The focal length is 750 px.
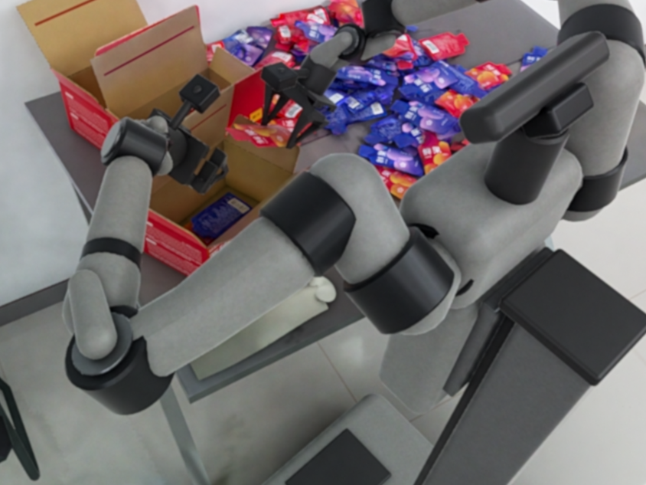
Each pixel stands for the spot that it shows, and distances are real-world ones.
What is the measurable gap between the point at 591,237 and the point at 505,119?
1961 mm

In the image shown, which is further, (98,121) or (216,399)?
(216,399)

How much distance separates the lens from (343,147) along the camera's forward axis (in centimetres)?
157.2

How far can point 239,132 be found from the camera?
3.892ft

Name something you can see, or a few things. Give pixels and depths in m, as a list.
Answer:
- red sachet (270,135): 1.224 m
- heaped blue sachet (386,158): 1.549 m

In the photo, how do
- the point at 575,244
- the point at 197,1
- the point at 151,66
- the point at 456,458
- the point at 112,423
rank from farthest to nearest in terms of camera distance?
the point at 575,244, the point at 112,423, the point at 197,1, the point at 151,66, the point at 456,458

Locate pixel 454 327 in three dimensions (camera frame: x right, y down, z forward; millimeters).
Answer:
(148, 96, 858)

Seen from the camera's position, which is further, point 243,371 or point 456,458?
point 243,371

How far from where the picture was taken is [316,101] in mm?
1175

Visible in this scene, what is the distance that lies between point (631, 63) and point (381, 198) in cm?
29.0

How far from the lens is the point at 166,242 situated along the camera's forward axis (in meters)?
1.298

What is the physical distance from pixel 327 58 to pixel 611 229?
64.50 inches

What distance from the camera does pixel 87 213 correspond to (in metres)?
1.638

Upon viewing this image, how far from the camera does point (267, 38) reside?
1.727 meters

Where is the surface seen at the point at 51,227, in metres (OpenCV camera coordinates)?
(-0.704, -0.038, 1.920)

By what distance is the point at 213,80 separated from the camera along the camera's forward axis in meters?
1.482

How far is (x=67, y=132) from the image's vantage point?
5.029ft

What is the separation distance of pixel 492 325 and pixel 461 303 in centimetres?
6.5
